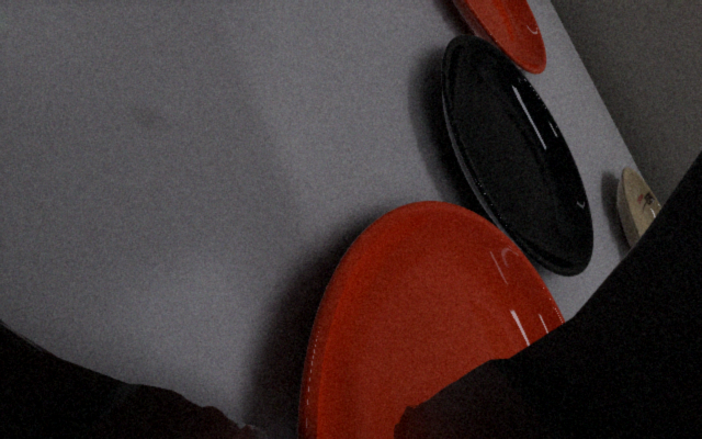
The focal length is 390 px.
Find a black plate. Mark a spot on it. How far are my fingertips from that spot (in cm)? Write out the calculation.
Where the fingertips would meet: pixel (334, 405), depth ≈ 8.0 cm
Black plate: pixel (547, 181), depth ≈ 26.3 cm
Forward = object depth - fingertip depth = 26.3 - 8.0 = 18.3 cm
Right of the fingertips ≈ 13.6 cm
Down from the fingertips ≈ -6.4 cm
Straight-line distance = √(forward² + right² + down²) = √(18.3² + 13.6² + (-6.4)²) = 23.7 cm
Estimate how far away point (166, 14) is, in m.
0.12
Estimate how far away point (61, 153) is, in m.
0.09
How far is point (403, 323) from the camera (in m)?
0.13
